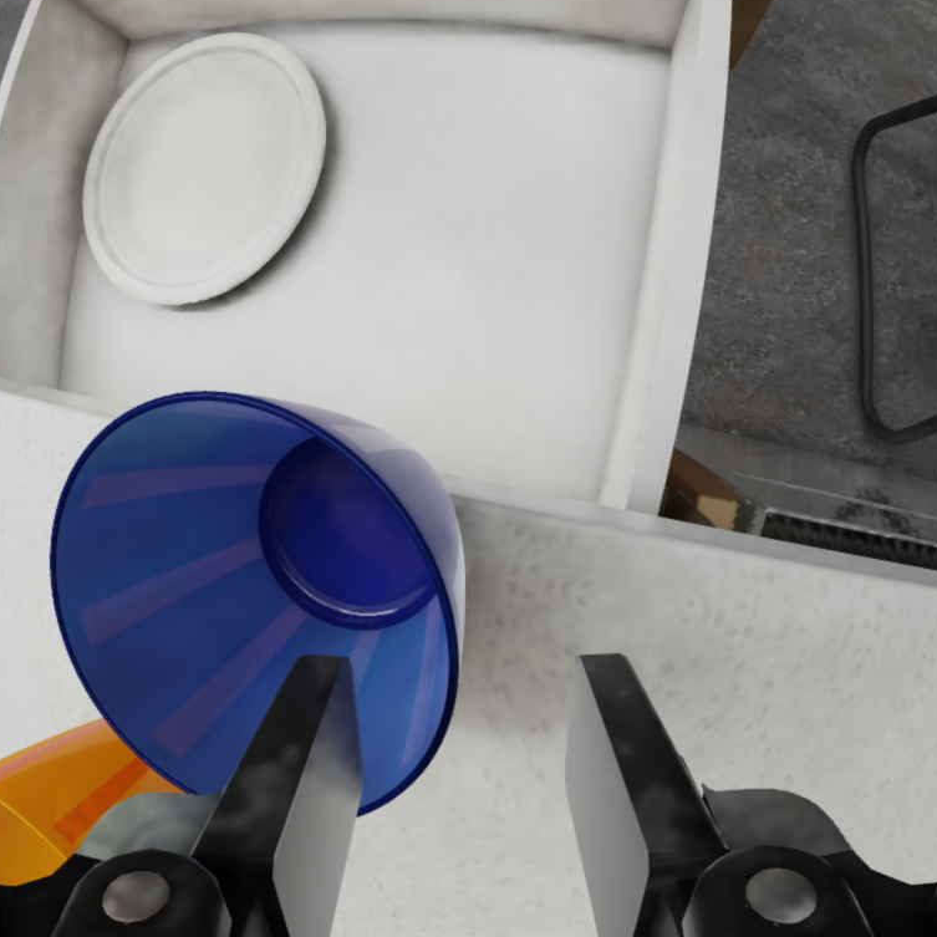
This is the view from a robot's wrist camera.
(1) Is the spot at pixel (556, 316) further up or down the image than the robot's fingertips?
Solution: Up.
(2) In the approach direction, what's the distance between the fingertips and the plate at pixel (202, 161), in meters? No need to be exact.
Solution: 0.28 m.
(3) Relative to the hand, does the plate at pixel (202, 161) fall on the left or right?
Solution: Left.
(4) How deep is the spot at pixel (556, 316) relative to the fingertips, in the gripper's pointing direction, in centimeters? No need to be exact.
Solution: 25 cm.
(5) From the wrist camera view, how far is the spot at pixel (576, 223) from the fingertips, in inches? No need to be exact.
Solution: 11 in.
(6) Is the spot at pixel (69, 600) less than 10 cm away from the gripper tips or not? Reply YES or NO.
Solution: YES.
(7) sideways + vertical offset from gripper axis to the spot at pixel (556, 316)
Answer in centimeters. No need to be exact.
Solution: Right by 5 cm, up by 7 cm.
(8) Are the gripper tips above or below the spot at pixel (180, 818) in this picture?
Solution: Above.
